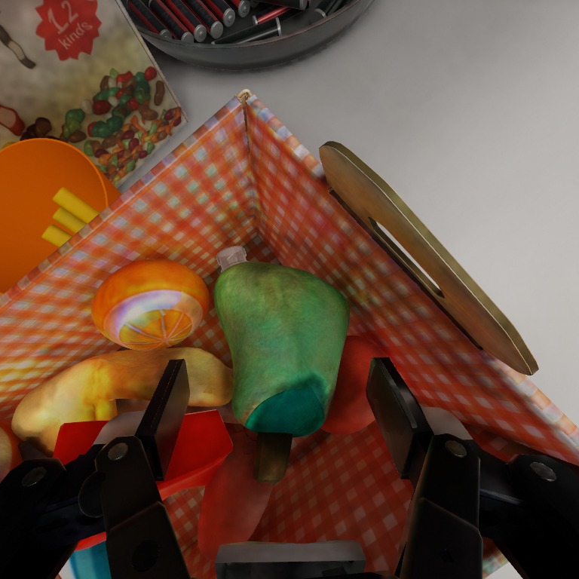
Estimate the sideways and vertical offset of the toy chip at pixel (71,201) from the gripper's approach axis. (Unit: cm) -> 12.2cm left, then 6.0cm up
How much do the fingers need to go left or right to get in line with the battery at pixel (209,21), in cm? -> 4.6cm left
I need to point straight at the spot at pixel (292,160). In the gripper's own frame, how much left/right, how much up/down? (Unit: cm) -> 0.5cm right, then 8.4cm up
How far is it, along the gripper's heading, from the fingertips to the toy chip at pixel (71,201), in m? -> 0.074m
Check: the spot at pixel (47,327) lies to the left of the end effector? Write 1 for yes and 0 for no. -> 1
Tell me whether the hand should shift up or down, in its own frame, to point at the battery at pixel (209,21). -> up
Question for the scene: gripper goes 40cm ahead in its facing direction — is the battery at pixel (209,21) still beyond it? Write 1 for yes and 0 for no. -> 0
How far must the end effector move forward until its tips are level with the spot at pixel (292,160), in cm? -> 1.3cm
